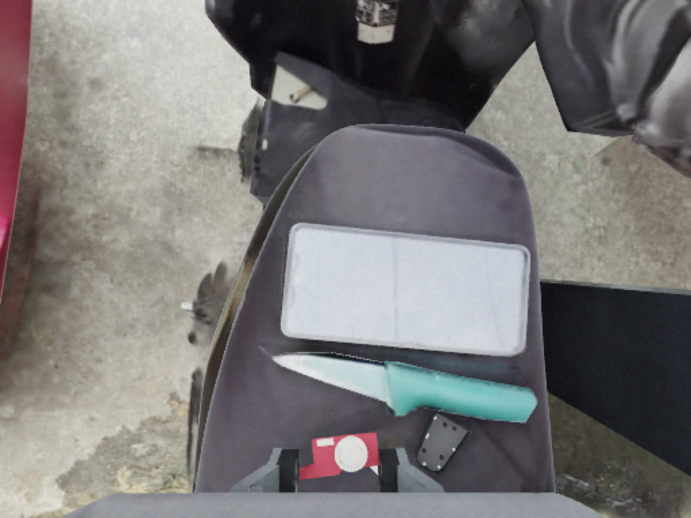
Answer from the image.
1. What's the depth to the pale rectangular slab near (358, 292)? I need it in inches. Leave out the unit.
8.2
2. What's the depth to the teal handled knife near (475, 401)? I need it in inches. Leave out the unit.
8.2
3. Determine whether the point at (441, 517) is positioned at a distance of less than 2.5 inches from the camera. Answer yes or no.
no
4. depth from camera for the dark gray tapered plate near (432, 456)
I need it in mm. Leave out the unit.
214
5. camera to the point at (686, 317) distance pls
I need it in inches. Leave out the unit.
9.9
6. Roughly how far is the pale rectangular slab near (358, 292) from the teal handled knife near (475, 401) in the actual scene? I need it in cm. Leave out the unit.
10.6
